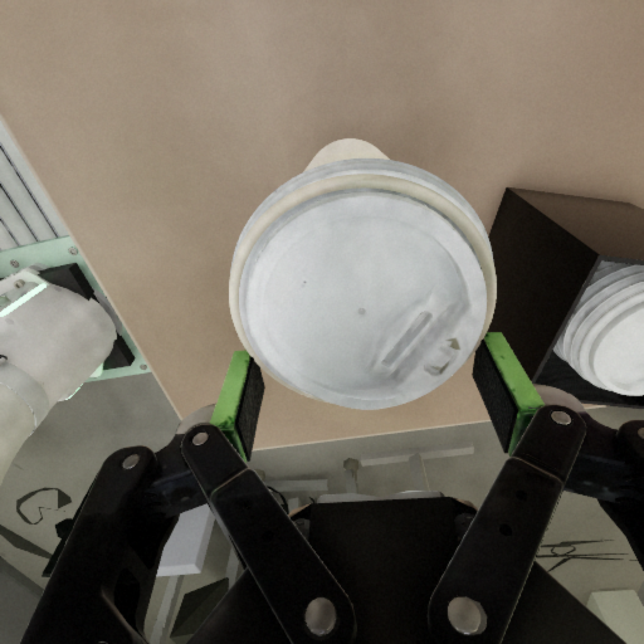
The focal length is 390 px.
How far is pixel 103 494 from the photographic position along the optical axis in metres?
0.099

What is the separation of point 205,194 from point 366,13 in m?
0.184

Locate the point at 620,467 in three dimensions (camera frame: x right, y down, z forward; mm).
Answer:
(73, 36, 95)

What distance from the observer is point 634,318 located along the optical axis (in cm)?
23.7

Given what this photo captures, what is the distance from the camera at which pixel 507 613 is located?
0.066 meters

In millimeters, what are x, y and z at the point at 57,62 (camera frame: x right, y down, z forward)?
(-198, -195, 292)

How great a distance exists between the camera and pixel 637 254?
22.4cm

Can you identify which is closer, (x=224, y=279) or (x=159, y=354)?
(x=224, y=279)

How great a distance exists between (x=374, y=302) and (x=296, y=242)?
0.033 metres

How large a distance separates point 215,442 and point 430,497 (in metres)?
0.058

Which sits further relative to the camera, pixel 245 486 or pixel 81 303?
pixel 81 303

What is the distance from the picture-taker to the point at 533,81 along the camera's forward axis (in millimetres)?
292

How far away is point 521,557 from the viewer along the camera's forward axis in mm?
72

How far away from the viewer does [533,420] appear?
102 millimetres

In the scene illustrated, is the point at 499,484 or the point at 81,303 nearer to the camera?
the point at 499,484

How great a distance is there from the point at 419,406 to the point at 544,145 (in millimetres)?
306

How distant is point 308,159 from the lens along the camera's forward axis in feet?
1.069
